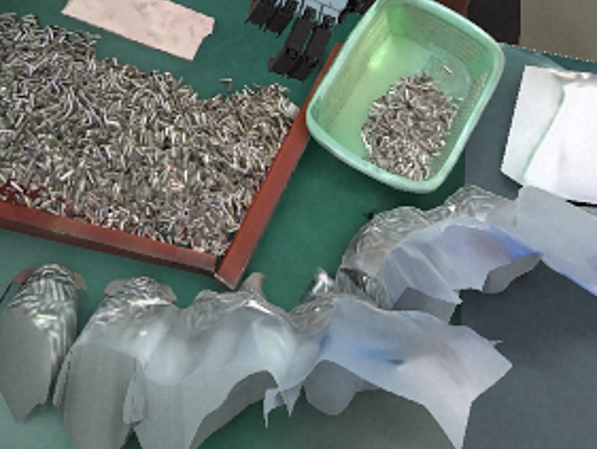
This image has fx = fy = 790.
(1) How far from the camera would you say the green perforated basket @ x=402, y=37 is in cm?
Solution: 123.4
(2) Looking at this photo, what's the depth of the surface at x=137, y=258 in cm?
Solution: 105.0
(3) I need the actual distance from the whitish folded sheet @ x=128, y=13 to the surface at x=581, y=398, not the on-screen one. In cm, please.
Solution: 84.5
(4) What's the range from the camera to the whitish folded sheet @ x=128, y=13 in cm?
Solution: 118.7
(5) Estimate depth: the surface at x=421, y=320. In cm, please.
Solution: 87.3
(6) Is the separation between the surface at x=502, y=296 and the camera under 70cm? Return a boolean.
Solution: false
